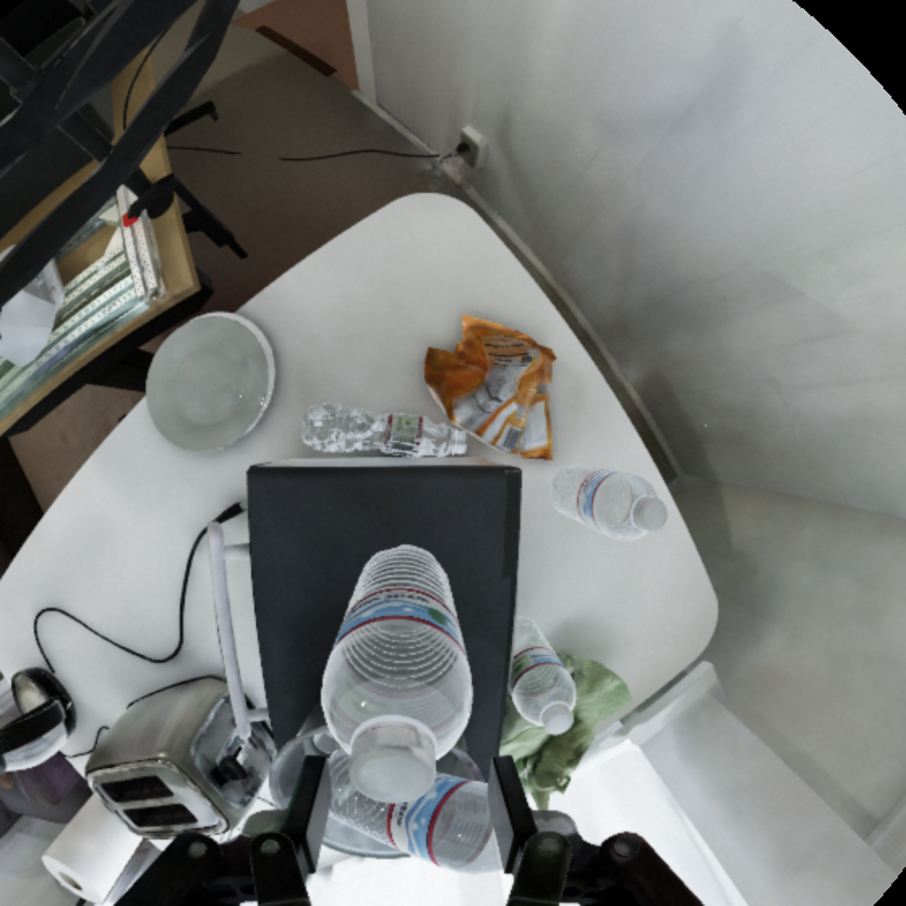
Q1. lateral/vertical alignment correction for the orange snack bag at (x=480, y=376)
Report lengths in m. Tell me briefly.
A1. That's 0.074m to the right and 0.185m up.

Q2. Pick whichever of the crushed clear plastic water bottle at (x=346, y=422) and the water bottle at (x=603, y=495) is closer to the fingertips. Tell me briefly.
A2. Pretty sure it's the water bottle.

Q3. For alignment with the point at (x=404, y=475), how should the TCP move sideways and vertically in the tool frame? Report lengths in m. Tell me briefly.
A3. Shift 0.003m to the left and 0.090m up.

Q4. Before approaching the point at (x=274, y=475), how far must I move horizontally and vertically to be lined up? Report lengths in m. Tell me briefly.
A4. 0.097m to the left and 0.091m up, then it's aligned.

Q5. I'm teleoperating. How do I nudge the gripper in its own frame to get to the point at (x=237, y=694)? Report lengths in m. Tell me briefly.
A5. Shift 0.145m to the left, 0.094m down and 0.183m forward.

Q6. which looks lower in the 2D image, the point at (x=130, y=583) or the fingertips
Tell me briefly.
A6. In the 2D image, the fingertips appear lower than the point at (x=130, y=583).

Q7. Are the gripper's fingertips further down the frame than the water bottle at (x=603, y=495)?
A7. Yes.

